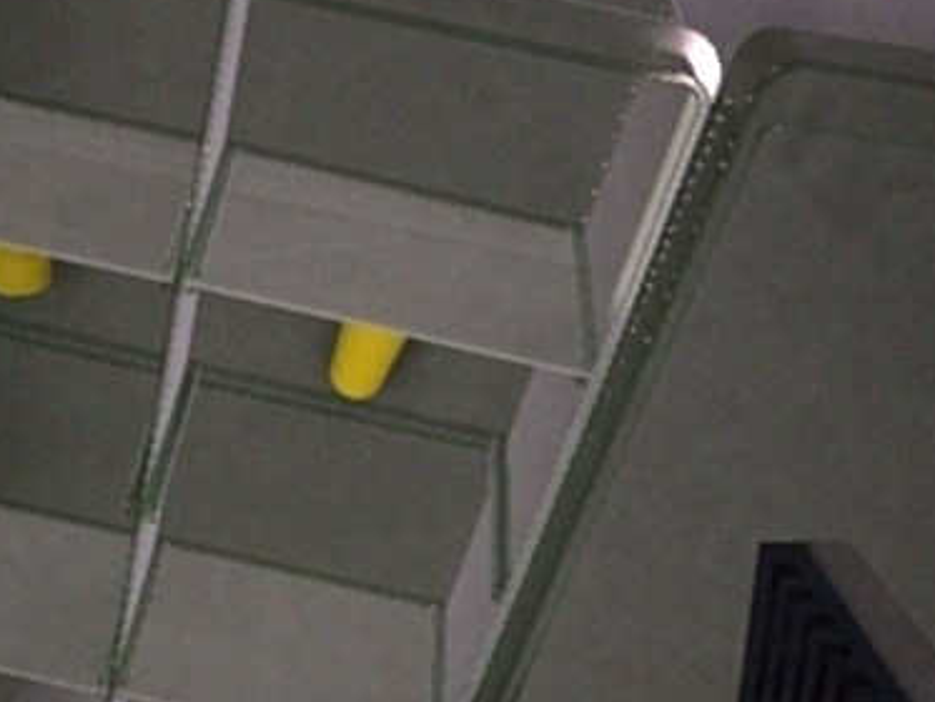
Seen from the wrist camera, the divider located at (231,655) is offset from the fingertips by 1.9cm left.
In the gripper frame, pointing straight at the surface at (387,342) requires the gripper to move down.
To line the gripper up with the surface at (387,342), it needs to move 0.9cm right.
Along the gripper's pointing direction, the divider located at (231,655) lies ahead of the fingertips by 11.8cm.
